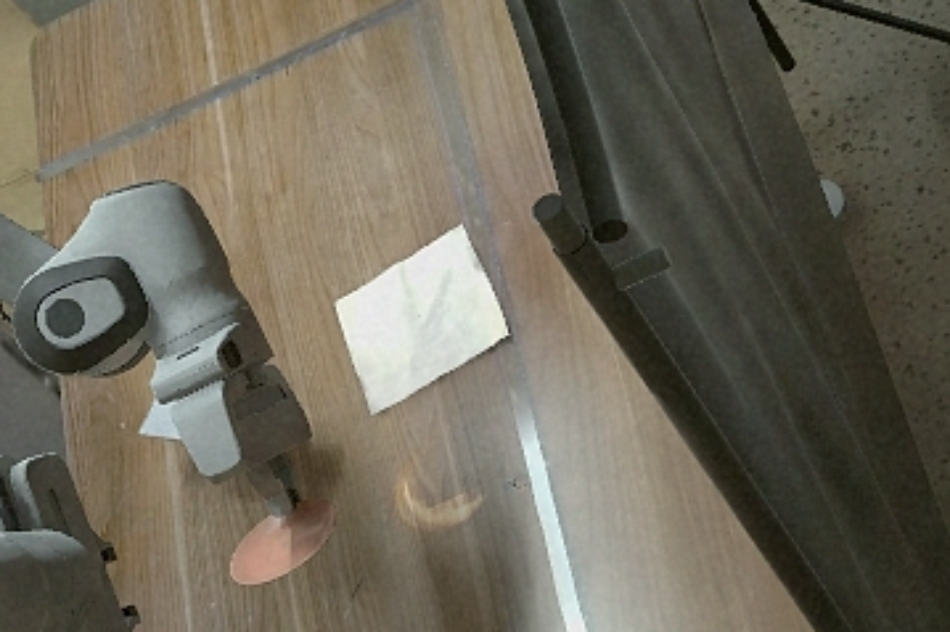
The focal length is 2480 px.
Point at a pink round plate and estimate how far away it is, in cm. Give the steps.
Location: (273, 546)
Edge pixels: (231, 576), (334, 507)
Apparent size = sqrt((334 - 231)^2 + (576 - 507)^2) = 124 px
Physical size ≈ 9.9 cm
Depth = focal length * physical size / apparent size = 2480 * 9.9 / 124 = 198.0 cm
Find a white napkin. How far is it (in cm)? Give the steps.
Location: (435, 289)
Edge pixels: (352, 359), (486, 279)
Apparent size = sqrt((486 - 352)^2 + (359 - 279)^2) = 156 px
Physical size ≈ 14.8 cm
Depth = focal length * physical size / apparent size = 2480 * 14.8 / 156 = 235.3 cm
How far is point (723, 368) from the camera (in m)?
1.393
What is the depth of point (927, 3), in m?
3.446
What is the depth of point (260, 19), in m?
2.645
